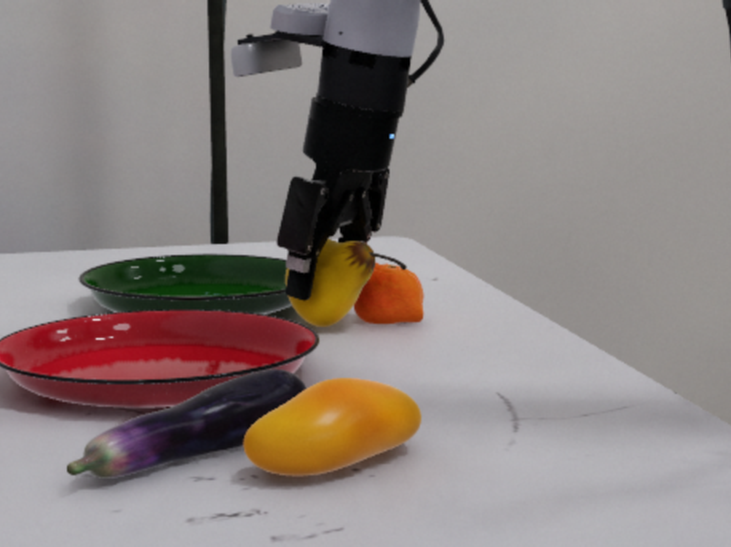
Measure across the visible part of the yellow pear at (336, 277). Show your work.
Real size ≈ 8.4 cm
Opposite edges: (295, 310), (371, 250)
Size in the image = √((371 - 295)² + (310 - 250)²) = 97 px
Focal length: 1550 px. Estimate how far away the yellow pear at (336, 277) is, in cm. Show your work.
Depth = focal length × real size / size in the image = 1550 × 8.4 / 97 = 134.2 cm
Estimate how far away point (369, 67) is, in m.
1.25
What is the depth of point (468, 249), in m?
2.27
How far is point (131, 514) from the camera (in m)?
0.87
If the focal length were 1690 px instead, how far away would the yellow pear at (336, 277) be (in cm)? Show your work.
Depth = focal length × real size / size in the image = 1690 × 8.4 / 97 = 146.4 cm
